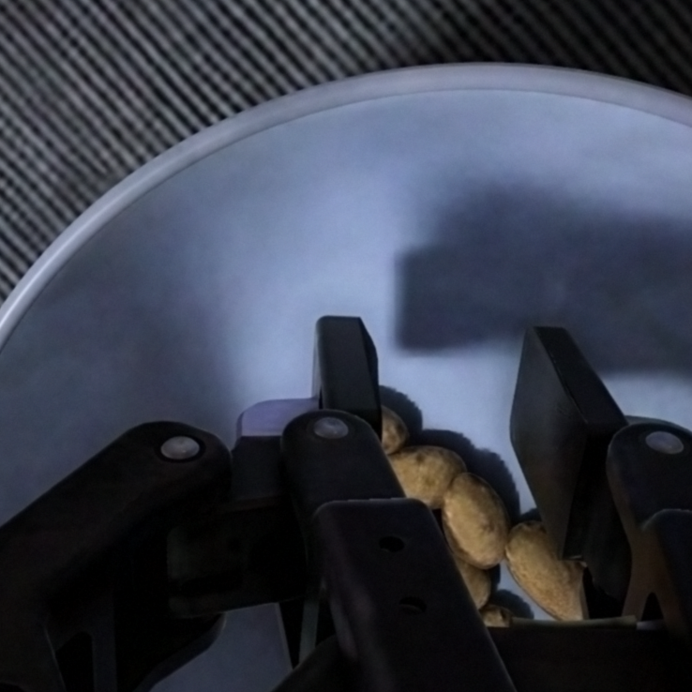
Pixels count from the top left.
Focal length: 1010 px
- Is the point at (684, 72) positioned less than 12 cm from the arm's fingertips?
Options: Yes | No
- Yes
